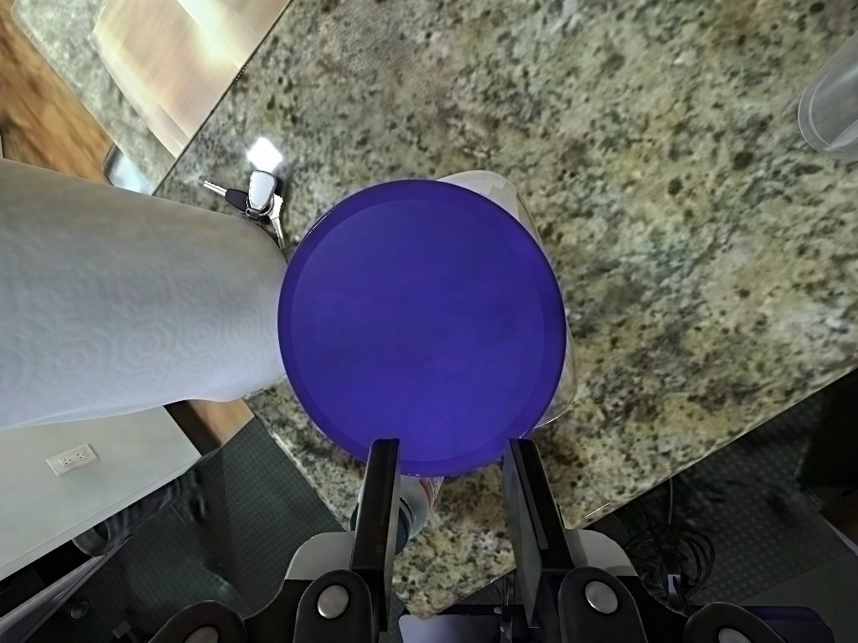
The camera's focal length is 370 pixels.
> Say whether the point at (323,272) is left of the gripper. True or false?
True.
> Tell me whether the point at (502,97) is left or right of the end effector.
right
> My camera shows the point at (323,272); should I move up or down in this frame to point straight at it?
up
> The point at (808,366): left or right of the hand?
right
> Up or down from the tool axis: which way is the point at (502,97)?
up
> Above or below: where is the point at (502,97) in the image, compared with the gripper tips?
Above.
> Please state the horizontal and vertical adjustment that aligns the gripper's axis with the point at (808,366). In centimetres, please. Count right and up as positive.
[25.1, -5.4]
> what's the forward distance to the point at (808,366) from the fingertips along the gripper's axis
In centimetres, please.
13.5
